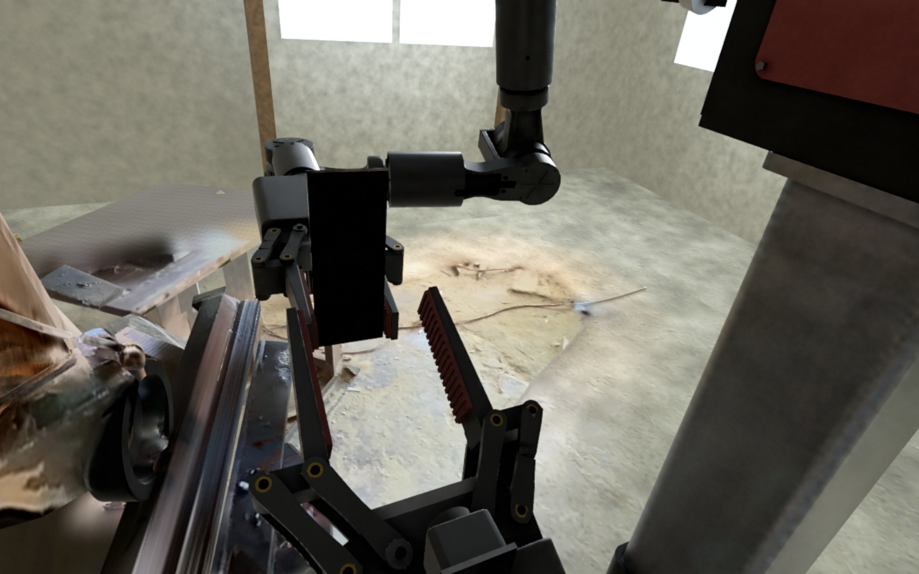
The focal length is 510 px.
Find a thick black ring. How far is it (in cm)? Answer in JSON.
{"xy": [105, 463], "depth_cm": 32.3}
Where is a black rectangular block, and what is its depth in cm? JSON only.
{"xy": [342, 204], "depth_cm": 29.3}
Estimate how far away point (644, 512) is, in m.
0.64
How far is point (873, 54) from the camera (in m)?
0.34
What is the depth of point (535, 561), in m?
0.20
